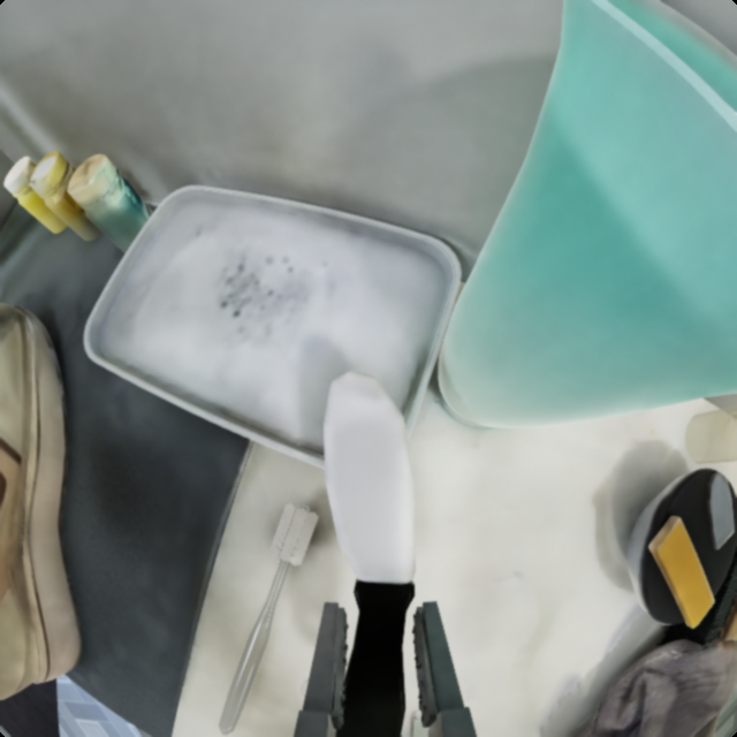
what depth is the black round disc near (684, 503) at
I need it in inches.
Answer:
5.2 in
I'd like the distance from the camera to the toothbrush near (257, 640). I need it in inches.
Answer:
5.7 in
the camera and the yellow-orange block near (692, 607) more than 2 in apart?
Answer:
Yes
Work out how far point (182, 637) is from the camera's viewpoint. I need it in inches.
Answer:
5.8 in
